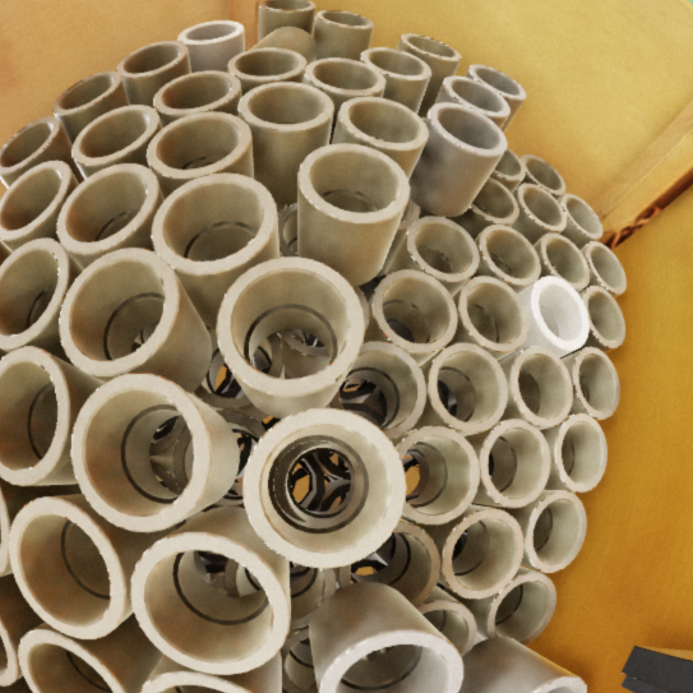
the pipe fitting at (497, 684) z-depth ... 62 mm.
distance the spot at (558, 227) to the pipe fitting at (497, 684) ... 186 mm.
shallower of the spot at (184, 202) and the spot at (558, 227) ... The spot at (184, 202).
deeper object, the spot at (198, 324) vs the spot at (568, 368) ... The spot at (568, 368).
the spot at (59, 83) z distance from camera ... 85 mm.
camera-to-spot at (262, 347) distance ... 127 mm.
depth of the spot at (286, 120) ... 118 mm.
